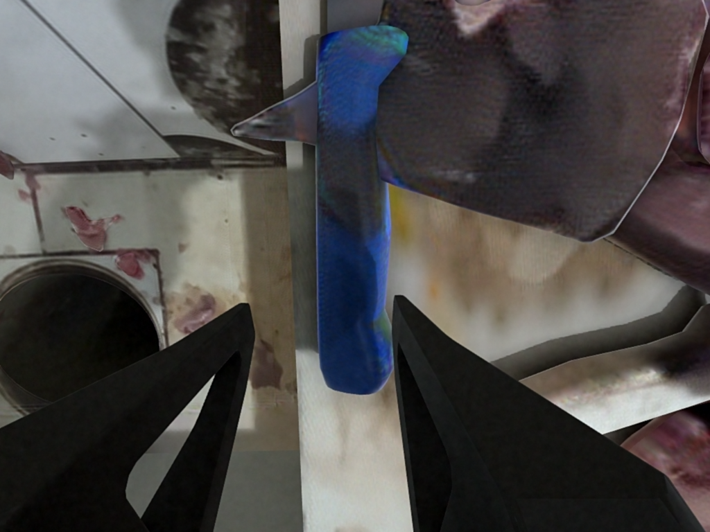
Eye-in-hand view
**Question:** Estimate how far from the lens the blue handled knife seen at column 373, row 48 is.
a: 23.9 cm
b: 5.3 cm
c: 11.3 cm
d: 50.7 cm
**Answer:** c: 11.3 cm

**Question:** Estimate how far from the lens pixel column 444, row 460 is.
a: 8.5 cm
b: 16.5 cm
**Answer:** a: 8.5 cm

**Question:** Estimate how far from the lens pixel column 254, row 382 is.
a: 48.0 cm
b: 105.1 cm
c: 230.2 cm
**Answer:** a: 48.0 cm

**Question:** Estimate how far from the lens pixel column 584, row 7 is.
a: 11.9 cm
b: 8.1 cm
**Answer:** a: 11.9 cm

**Question:** Estimate how far from the lens pixel column 601, row 348 is.
a: 15.7 cm
b: 31.1 cm
c: 11.1 cm
d: 22.1 cm
**Answer:** a: 15.7 cm

**Question:** Estimate how far from the lens pixel column 337, row 120 is.
a: 20.0 cm
b: 11.9 cm
**Answer:** b: 11.9 cm

**Question:** Measure pixel column 669, row 228 to the blue handled knife seen at column 373, row 48, straight line.
a: 6.6 cm
b: 12.6 cm
**Answer:** b: 12.6 cm

